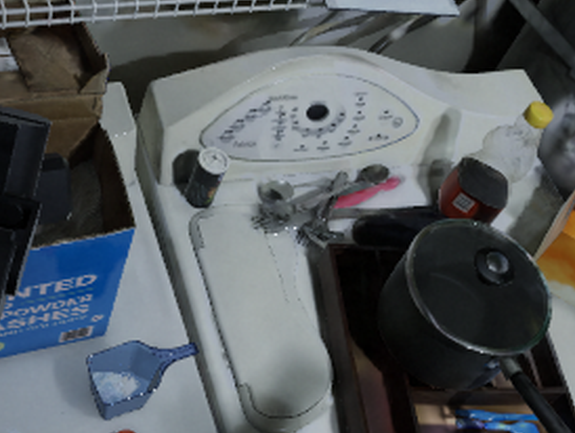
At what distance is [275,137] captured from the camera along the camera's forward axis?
1.310 m

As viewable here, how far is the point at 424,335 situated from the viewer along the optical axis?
1083 mm

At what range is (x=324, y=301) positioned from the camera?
4.056 feet

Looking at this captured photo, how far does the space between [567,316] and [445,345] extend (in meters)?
0.366

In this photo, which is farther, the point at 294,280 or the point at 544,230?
the point at 544,230

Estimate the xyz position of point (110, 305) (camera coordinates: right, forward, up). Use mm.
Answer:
(-208, 1056, -104)

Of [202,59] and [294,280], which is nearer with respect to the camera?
[294,280]

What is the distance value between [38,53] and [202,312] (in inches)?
15.60

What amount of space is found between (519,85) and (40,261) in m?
0.936

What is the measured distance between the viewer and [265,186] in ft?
4.328

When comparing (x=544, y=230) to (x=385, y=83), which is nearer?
(x=385, y=83)

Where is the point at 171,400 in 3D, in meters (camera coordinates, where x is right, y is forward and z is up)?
(-0.142, 1.100, -0.222)

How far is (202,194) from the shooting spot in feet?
4.075

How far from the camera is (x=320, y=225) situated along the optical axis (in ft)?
4.295

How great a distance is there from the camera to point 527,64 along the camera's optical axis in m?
1.703

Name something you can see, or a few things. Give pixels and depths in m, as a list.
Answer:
- blue scoop (137, 373): 1.101 m
- bottle (483, 190): 1.322 m

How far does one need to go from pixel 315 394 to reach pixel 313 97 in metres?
0.430

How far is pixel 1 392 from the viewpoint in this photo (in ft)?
3.427
